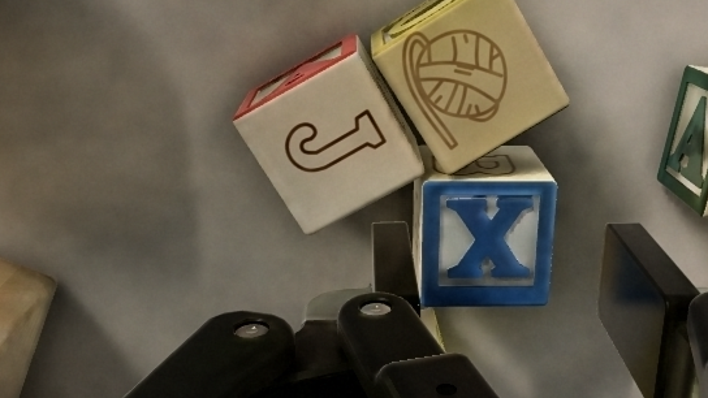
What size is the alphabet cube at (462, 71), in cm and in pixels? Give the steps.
Actual size ≈ 3.0 cm
Edge pixels: (404, 107), (532, 31)
Size in the image = √((532 − 404)² + (107 − 31)²) = 149 px
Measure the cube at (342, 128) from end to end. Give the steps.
Actual size ≈ 3.2 cm
Edge pixels: (265, 173), (394, 100)
Size in the image = √((394 − 265)² + (173 − 100)²) = 148 px
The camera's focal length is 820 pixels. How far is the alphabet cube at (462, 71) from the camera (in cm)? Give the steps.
Depth = focal length × actual size / size in the image = 820 × 3.0 / 149 = 16.5 cm
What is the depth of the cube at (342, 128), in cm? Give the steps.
Depth = focal length × actual size / size in the image = 820 × 3.2 / 148 = 17.7 cm
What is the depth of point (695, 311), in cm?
12.6
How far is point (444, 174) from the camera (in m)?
0.180
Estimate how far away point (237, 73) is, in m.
0.196
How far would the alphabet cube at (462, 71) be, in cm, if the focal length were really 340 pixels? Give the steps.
Depth = focal length × actual size / size in the image = 340 × 3.0 / 149 = 6.8 cm
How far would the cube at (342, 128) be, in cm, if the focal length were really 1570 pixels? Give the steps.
Depth = focal length × actual size / size in the image = 1570 × 3.2 / 148 = 33.9 cm
